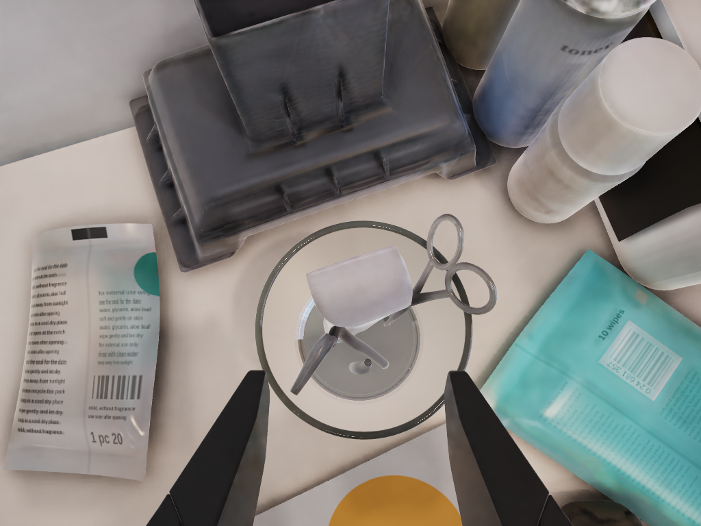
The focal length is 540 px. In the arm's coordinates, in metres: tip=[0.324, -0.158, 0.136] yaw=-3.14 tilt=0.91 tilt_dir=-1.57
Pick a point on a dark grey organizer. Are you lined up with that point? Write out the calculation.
Dark grey organizer: pixel (329, 133)
Where the gripper would land if it went straight down: (352, 373)
Offset right in the image ≈ -0.012 m
Offset up in the image ≈ 0.109 m
Image right, in the arm's axes = (cos(yaw), sin(yaw)) = (cos(-3.14), sin(-3.14)) = (-1.000, -0.002)
Image up, in the arm's axes = (-sin(yaw), cos(yaw)) = (0.002, -1.000)
Move = offset right * image right + offset up * image up = -0.012 * (-1.000, -0.002) + 0.109 * (0.002, -1.000) = (0.012, -0.109) m
Target = tip + move = (0.324, -0.158) + (0.012, -0.109) = (0.336, -0.267) m
Distance to move = sqrt(0.012^2 + (-0.109)^2) = 0.110 m
Lined up (within 0.02 m)? 0.110 >= 0.02, so no
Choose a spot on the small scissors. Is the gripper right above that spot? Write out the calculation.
Small scissors: pixel (417, 296)
Where the gripper would land if it went straight down: (352, 373)
Offset right in the image ≈ 0.024 m
Offset up in the image ≈ 0.030 m
Image right, in the arm's axes = (cos(yaw), sin(yaw)) = (cos(-3.14), sin(-3.14)) = (-1.000, -0.002)
Image up, in the arm's axes = (-sin(yaw), cos(yaw)) = (0.002, -1.000)
Move = offset right * image right + offset up * image up = 0.024 * (-1.000, -0.002) + 0.030 * (0.002, -1.000) = (-0.024, -0.030) m
Target = tip + move = (0.324, -0.158) + (-0.024, -0.030) = (0.300, -0.188) m
Distance to move = sqrt((-0.024)^2 + (-0.030)^2) = 0.038 m
Lined up (within 0.02 m)? 0.038 >= 0.02, so no
